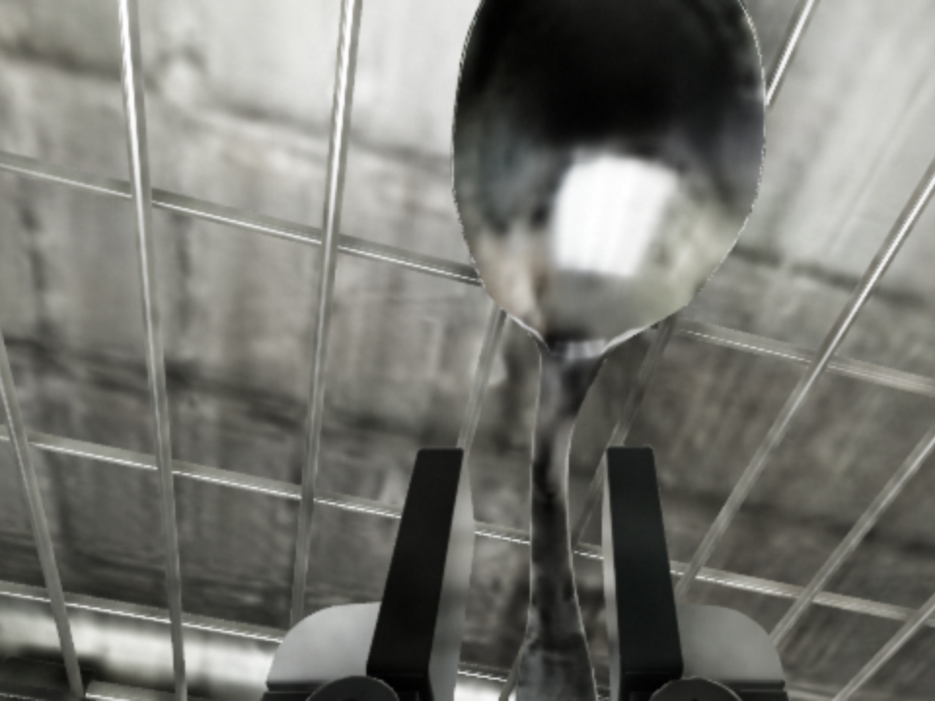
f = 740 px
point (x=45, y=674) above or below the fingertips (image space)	below
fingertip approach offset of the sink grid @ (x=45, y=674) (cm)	2.3
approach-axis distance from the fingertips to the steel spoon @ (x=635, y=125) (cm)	1.2
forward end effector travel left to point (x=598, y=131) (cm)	1.2
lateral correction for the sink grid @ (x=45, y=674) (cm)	left 13.1
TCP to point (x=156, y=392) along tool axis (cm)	1.7
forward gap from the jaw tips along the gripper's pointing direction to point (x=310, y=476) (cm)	1.7
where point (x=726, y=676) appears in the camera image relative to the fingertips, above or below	below
